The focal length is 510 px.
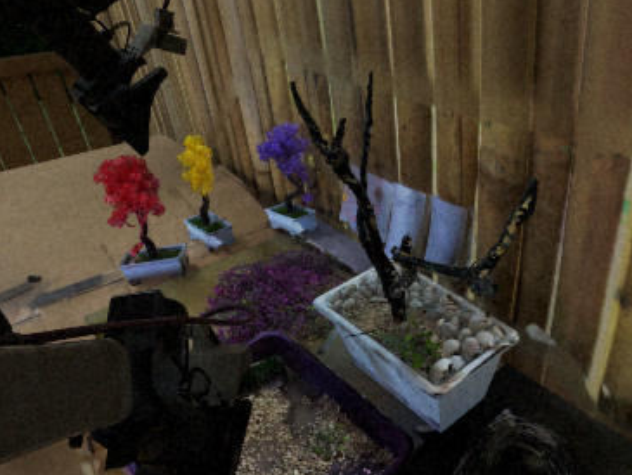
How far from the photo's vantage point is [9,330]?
31.04 inches

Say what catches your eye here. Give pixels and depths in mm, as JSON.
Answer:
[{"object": "white planter", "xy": [430, 403], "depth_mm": 587}, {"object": "yellow bonsai", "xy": [198, 227], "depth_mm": 1130}, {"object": "purple gravel tray", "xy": [302, 377], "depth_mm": 751}, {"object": "red bonsai", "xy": [135, 191], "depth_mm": 987}, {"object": "paper slip", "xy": [445, 252], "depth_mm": 835}]

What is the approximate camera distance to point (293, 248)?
42.57 inches

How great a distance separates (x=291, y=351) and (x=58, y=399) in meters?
0.475

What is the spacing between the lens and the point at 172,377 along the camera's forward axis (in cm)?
43.4

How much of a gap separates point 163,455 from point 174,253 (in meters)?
0.621

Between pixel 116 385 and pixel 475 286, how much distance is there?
0.754ft

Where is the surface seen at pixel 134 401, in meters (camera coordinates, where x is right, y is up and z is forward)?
(-0.109, -0.107, 0.379)

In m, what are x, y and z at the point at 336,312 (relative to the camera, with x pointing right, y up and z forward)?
(0.037, -0.103, 0.702)

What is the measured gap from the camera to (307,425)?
0.683 meters

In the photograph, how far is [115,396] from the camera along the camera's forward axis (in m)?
0.358

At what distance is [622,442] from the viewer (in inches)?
21.45

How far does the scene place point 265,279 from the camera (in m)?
0.887

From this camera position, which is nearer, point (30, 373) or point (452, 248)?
point (30, 373)

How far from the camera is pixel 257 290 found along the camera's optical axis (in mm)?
858

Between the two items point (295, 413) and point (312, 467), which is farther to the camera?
point (295, 413)

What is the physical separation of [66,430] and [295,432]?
401 millimetres

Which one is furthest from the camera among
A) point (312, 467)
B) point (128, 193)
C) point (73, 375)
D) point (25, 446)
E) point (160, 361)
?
point (128, 193)
